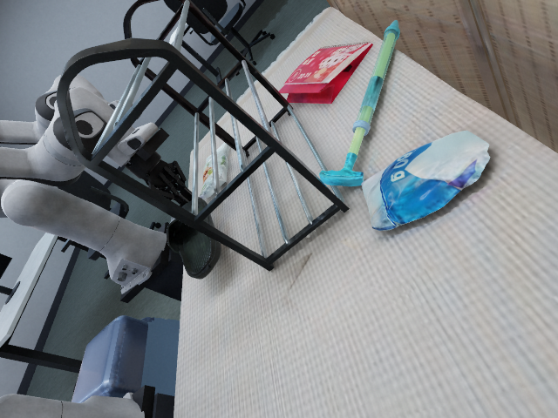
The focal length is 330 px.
Work out how far the surface at <469, 195> is from the camera's viewpoint.
around 40.9 cm
More than 40 cm between the camera and the red desk calendar at pixel <341, 64>?
yes
Taking the surface at <316, 251> as the closer one, how much farther is the surface at <180, 10>?
around 13.1 cm
Depth-wise, which is further back, the surface at <149, 0> or the surface at <438, 417>?
the surface at <149, 0>
Looking at this photo, what's the depth of the shoe rack at pixel <114, 176>?
around 42.8 cm
Tell which is farther away: the surface at <348, 414> or the surface at <191, 412>.
the surface at <191, 412>
